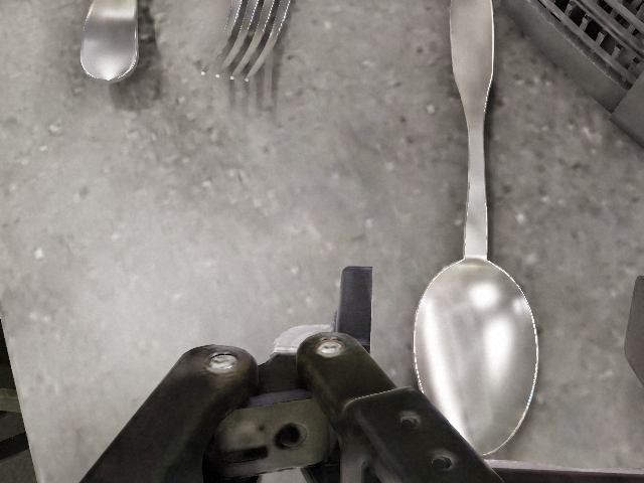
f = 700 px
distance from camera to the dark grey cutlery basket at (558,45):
24cm
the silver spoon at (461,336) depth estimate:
23cm
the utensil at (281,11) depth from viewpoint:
26cm
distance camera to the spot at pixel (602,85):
24cm
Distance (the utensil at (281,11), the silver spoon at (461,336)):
14cm
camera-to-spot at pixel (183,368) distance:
12cm
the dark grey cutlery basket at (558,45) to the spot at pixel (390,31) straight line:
6cm
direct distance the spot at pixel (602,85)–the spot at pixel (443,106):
5cm
